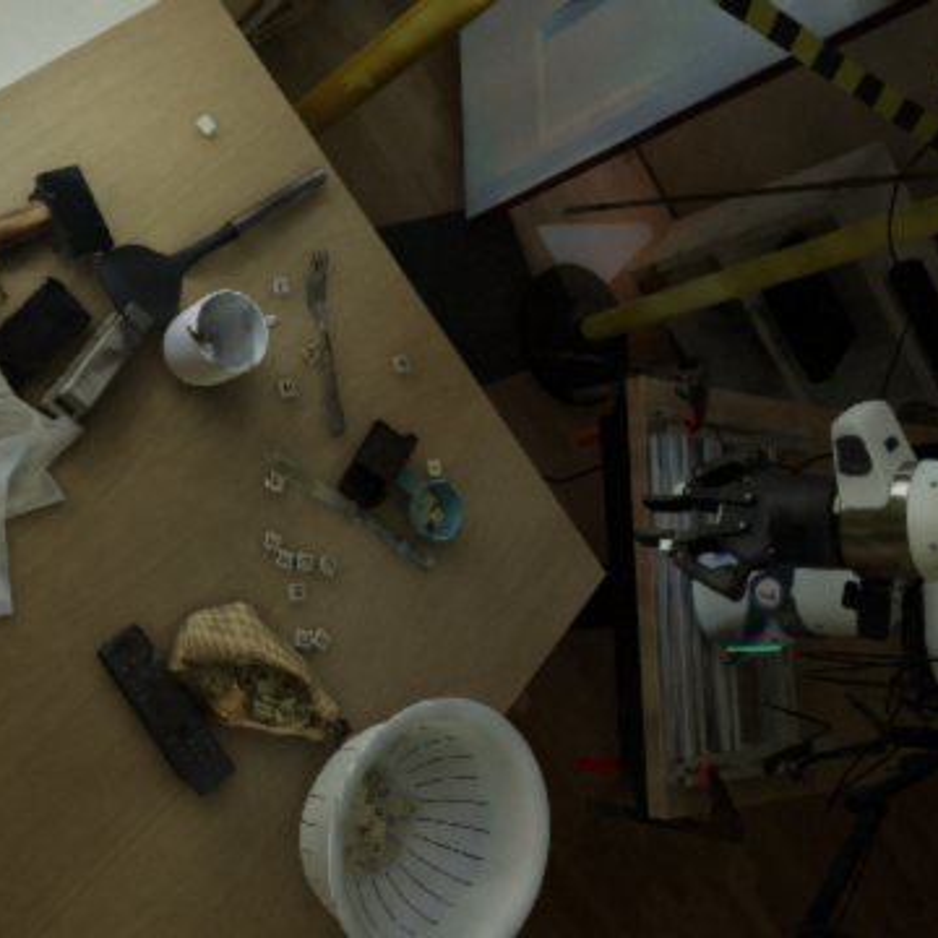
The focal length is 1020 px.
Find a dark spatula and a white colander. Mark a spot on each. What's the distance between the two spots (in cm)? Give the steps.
Dark spatula: at (139, 277), depth ≈ 104.0 cm
White colander: at (527, 822), depth ≈ 105.7 cm
Offset in the image plane ≈ 68.8 cm
Depth offset = 105.7 - 104.0 = 1.7 cm
Distance = sqrt(offset in the image plane^2 + depth offset^2) = sqrt(68.8^2 + 1.7^2) = 68.8 cm
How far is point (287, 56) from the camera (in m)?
2.139
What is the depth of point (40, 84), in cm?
103.0
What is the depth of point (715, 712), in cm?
141.3
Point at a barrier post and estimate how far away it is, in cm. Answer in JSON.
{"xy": [366, 69], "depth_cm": 151.7}
